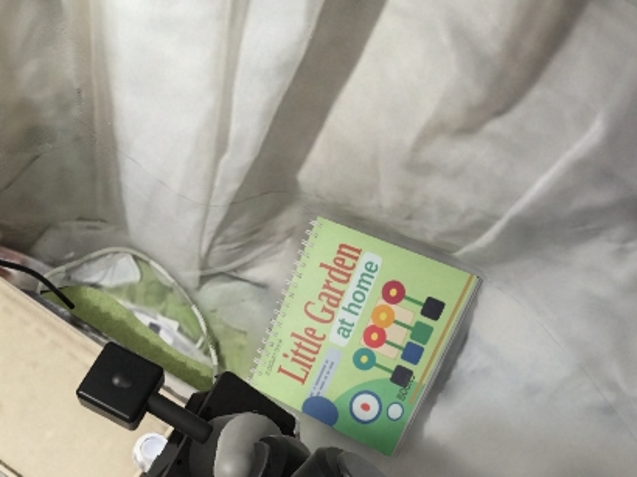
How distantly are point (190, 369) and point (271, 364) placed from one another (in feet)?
0.33

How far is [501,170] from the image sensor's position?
1.851 feet

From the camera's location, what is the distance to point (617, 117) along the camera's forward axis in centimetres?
50.4

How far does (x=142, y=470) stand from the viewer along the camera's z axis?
578 millimetres

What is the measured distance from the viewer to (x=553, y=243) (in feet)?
2.06

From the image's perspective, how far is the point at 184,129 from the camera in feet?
2.10

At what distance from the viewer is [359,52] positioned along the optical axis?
57.1 centimetres

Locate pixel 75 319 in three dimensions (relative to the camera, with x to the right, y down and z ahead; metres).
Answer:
(-0.215, 0.071, 0.674)

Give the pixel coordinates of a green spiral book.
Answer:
(365, 347)

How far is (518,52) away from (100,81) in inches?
13.34

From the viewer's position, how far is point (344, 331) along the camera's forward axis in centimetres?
74.5

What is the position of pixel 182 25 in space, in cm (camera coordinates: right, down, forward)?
(-9.8, -15.0, 57.0)

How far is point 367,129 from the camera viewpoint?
61.1 centimetres
